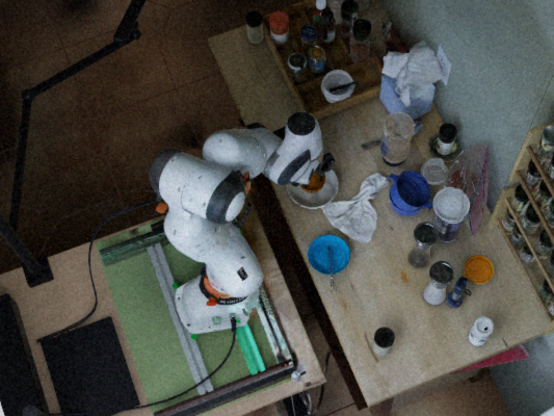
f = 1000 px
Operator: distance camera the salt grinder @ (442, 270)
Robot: 2.50 metres
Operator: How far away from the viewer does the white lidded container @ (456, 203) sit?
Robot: 2.55 metres
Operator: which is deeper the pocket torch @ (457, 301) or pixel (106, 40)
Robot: pixel (106, 40)
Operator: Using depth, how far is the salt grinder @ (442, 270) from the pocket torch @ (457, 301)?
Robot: 0.16 metres
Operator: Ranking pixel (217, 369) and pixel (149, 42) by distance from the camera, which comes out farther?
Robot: pixel (149, 42)
